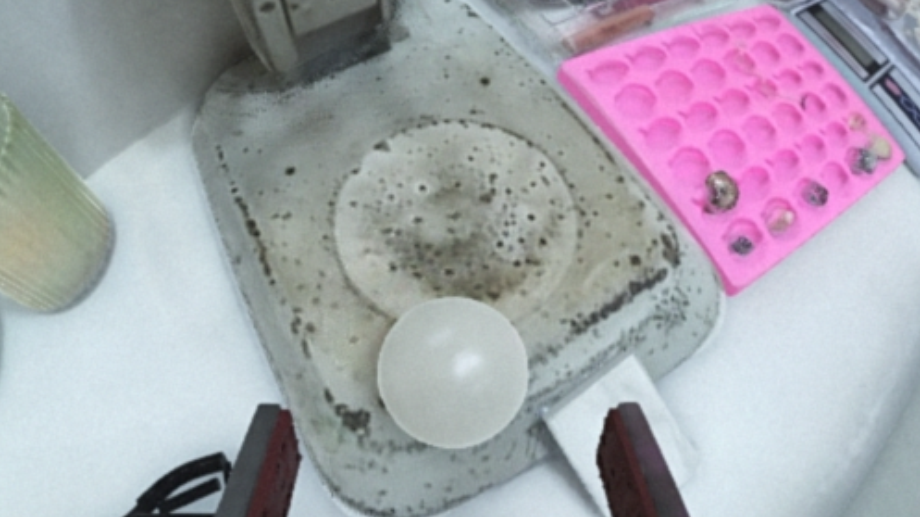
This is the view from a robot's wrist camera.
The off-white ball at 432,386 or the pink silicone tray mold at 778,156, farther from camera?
the pink silicone tray mold
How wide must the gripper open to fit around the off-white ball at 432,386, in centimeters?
approx. 4.5 cm
